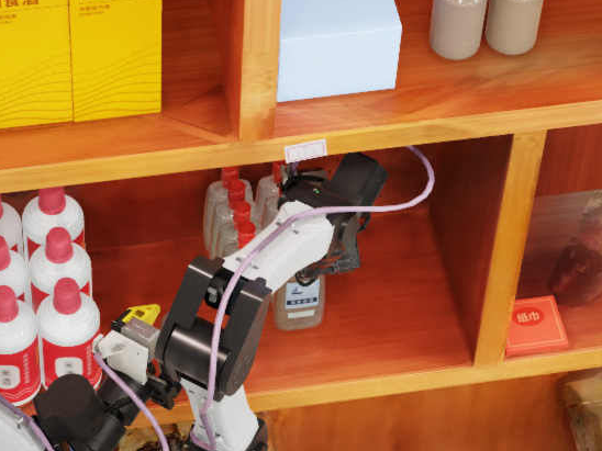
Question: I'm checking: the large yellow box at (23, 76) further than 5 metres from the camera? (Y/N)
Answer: N

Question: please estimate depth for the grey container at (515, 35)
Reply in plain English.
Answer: The scene depth at the grey container at (515, 35) is 2.72 metres.

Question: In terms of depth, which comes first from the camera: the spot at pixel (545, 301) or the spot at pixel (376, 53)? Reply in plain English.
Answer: Of the two, the spot at pixel (545, 301) and the spot at pixel (376, 53), the one nearest the camera is the spot at pixel (376, 53).

